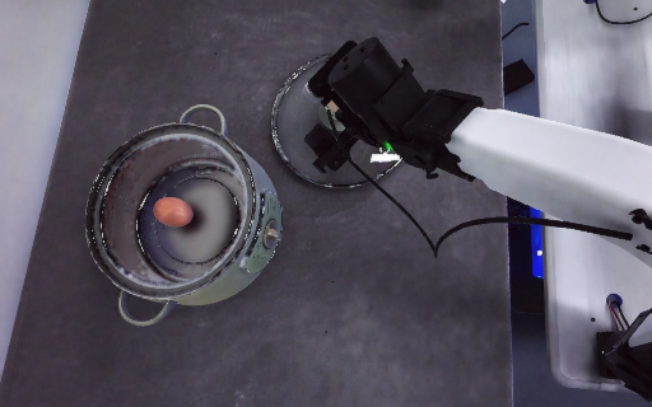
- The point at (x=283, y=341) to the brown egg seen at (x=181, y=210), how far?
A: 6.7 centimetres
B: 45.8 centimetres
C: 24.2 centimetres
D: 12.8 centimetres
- C
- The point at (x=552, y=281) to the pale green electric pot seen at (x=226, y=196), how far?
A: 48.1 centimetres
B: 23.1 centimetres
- A
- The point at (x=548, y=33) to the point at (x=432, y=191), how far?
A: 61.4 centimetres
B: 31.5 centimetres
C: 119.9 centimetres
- B
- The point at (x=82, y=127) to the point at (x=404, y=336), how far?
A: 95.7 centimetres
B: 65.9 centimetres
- B
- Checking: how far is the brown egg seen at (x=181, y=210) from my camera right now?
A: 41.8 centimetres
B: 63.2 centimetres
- B
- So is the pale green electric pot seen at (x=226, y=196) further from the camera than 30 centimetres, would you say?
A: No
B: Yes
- B
